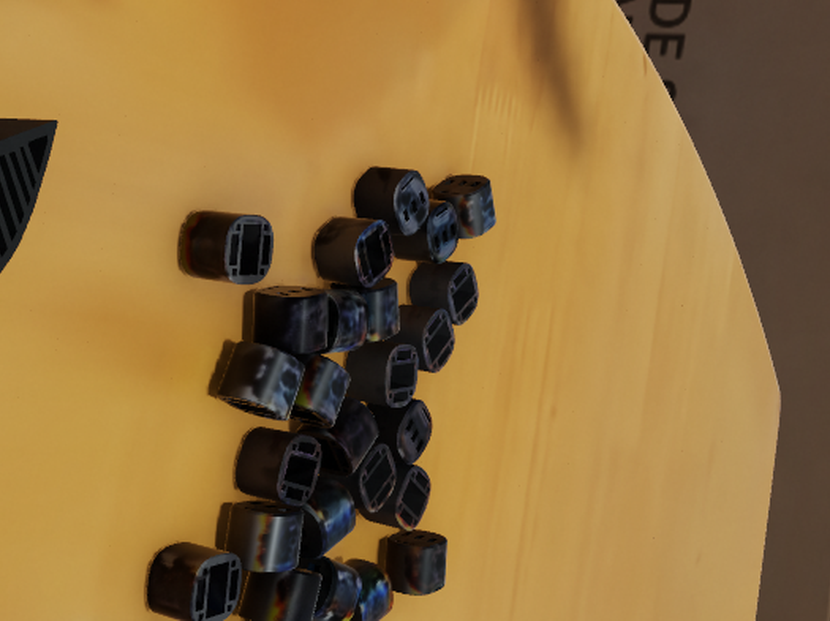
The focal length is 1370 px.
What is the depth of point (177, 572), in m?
0.283
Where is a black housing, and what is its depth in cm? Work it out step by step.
Pixel: (291, 466)
Edge pixels: (238, 455), (317, 475)
Apparent size = √((317 − 238)² + (475 − 455)²) = 81 px
True size ≈ 1.9 cm
Depth = focal length × true size ÷ apparent size = 1370 × 1.9 ÷ 81 = 32.1 cm
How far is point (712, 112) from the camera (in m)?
1.635
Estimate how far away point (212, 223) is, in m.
0.286
